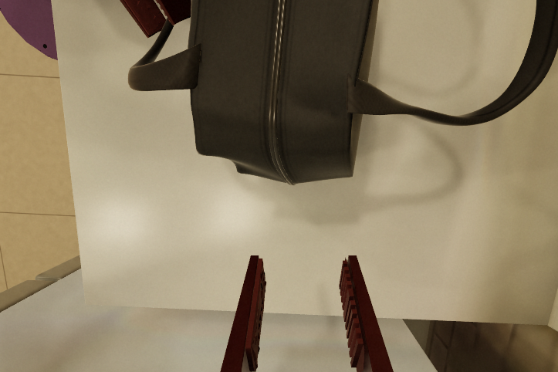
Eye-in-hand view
The approach-axis offset between the TCP and the black bag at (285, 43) is 2.8 in.
To line the gripper up with the black bag, it needs to move 0.4 in to the left.
The forward distance from the fingertips along the gripper's axis to the surface at (185, 79) is 2.5 in.
The surface at (338, 42) sits 4.5 in from the gripper's fingertips.
Distance from the fingertips to the surface at (225, 141): 3.5 in.
